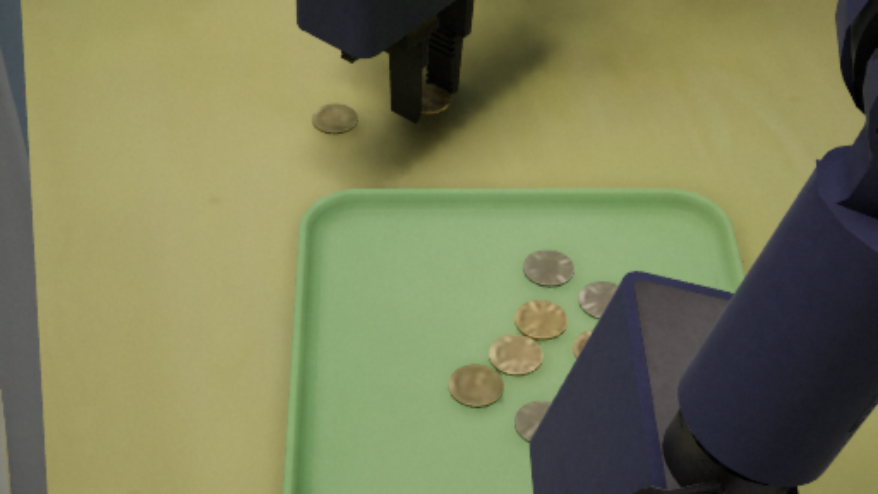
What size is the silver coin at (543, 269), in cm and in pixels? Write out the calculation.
Actual size ≈ 2.4 cm
Endpoints: (523, 269), (574, 269)
Apparent size = 574 - 523 = 51 px
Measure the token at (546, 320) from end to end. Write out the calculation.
Actual size ≈ 2.4 cm
Endpoints: (514, 320), (567, 320)
Apparent size = 567 - 514 = 53 px
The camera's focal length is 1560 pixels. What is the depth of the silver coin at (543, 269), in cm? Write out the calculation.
Distance = focal length · actual size / apparent size = 1560 · 2.4 / 51 = 73.4 cm
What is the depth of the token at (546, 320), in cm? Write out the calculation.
Distance = focal length · actual size / apparent size = 1560 · 2.4 / 53 = 70.6 cm
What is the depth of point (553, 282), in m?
0.717
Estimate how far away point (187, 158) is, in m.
0.782
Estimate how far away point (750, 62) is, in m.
0.853
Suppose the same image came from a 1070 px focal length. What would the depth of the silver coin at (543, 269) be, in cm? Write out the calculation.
Distance = focal length · actual size / apparent size = 1070 · 2.4 / 51 = 50.4 cm
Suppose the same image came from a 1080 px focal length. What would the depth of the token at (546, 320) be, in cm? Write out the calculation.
Distance = focal length · actual size / apparent size = 1080 · 2.4 / 53 = 48.9 cm
